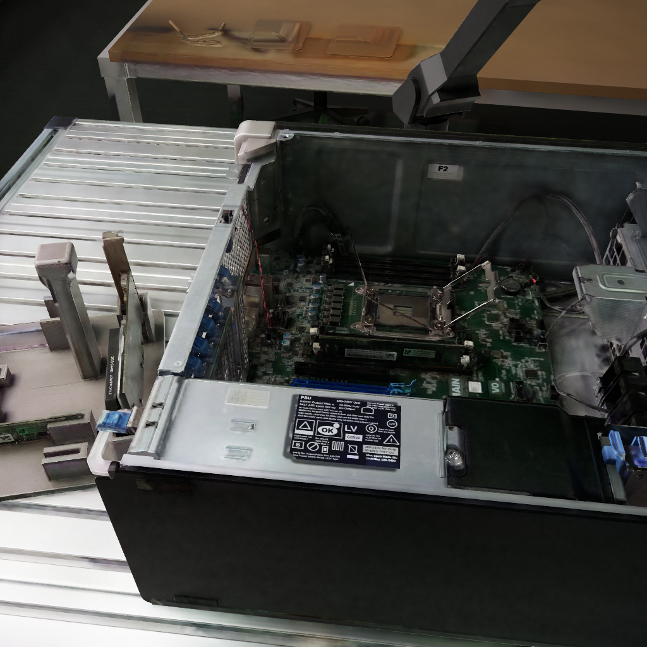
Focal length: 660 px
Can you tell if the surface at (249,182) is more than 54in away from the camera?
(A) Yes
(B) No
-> B
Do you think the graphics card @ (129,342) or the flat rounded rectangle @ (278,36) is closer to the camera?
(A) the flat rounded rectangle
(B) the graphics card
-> B
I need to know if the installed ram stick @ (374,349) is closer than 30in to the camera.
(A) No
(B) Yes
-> B
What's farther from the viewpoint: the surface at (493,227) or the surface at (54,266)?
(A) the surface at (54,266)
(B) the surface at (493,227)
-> B
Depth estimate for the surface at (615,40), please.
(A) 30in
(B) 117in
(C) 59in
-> C
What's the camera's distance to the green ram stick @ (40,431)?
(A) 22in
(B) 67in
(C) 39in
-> A
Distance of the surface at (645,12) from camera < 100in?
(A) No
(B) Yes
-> B
